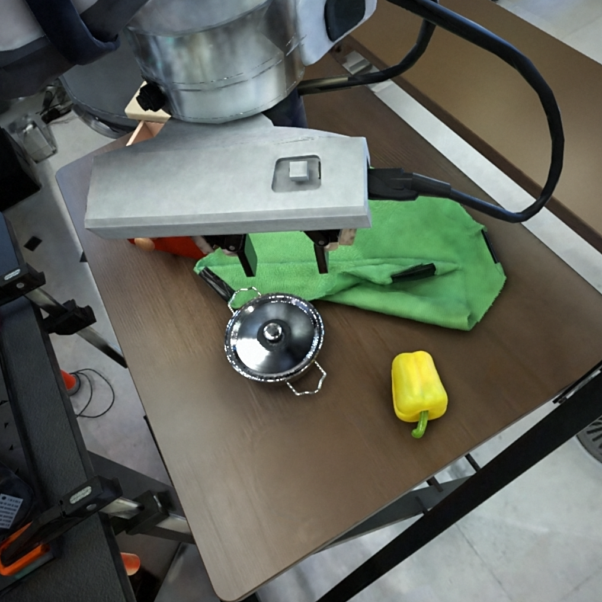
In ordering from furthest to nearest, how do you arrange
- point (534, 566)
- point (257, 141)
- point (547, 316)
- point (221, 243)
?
point (534, 566)
point (547, 316)
point (221, 243)
point (257, 141)

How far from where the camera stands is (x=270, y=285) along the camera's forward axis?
0.545 metres

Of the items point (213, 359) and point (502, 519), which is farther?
point (502, 519)

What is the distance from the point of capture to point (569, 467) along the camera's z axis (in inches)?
41.33

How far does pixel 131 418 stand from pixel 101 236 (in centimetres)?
115.3

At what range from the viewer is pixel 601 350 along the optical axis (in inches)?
17.94

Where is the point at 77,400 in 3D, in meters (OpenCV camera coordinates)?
(-0.615, 0.273, 1.343)

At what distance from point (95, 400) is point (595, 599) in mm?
1228

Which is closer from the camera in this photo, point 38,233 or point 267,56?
point 267,56

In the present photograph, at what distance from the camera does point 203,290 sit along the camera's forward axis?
22.37 inches

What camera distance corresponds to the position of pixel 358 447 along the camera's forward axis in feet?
1.472

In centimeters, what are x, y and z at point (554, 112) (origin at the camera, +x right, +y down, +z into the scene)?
(10.8, -8.0, 20.8)

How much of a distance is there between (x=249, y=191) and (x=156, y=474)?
1.141 m

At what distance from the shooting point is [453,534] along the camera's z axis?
1.025 meters

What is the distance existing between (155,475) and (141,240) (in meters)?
0.838

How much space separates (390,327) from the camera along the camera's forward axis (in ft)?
1.653

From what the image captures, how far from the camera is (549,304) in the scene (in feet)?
1.598
